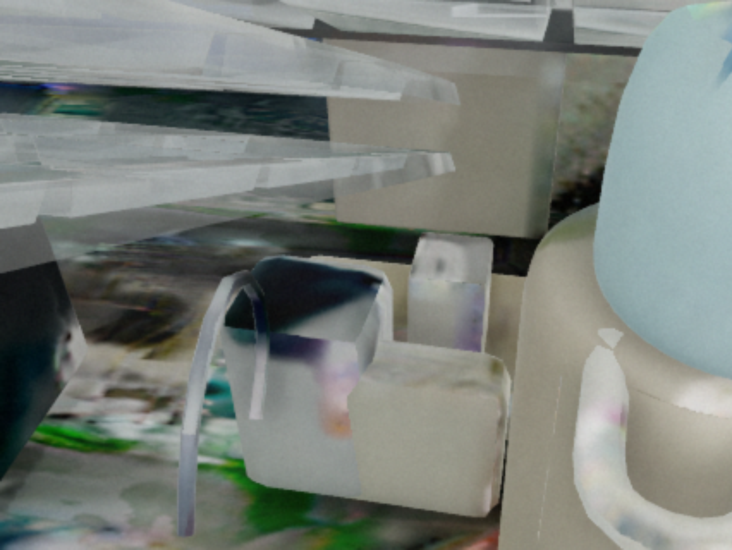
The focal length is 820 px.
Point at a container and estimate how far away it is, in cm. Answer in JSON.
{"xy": [286, 337], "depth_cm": 23.0}
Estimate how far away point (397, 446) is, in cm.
24.8
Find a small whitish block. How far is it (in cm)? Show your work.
Position in the image: (456, 320)
Edges: (408, 288), (489, 295)
Apparent span = sqrt((489 - 408)^2 + (295 - 288)^2) = 81 px
True span ≈ 2.6 cm
Depth = focal length * true span / apparent span = 820 * 2.6 / 81 = 26.3 cm
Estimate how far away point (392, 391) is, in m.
0.236
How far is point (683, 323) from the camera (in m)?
0.147
